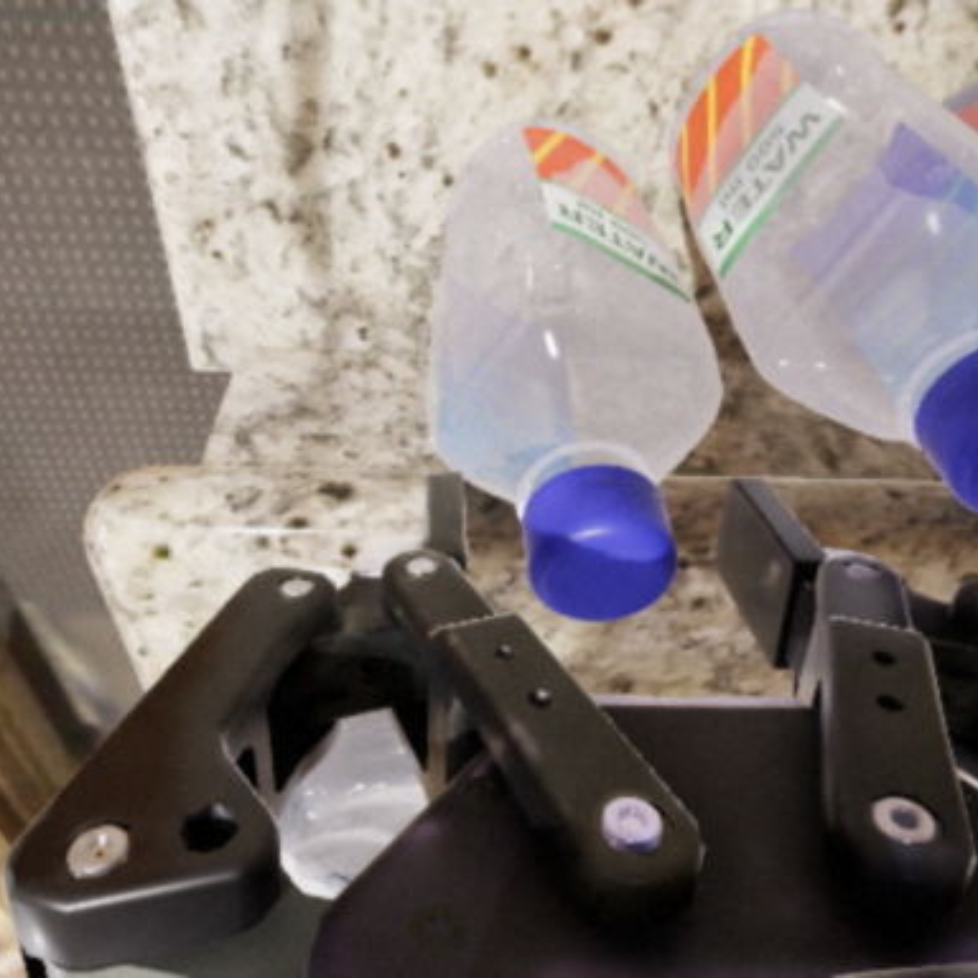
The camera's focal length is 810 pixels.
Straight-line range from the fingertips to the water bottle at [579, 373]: 0.03 metres.
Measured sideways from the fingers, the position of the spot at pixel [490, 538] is 0.02 metres left.
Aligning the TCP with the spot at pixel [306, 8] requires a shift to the left.
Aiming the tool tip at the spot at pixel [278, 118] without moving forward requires 0.09 metres left and 0.08 metres up.
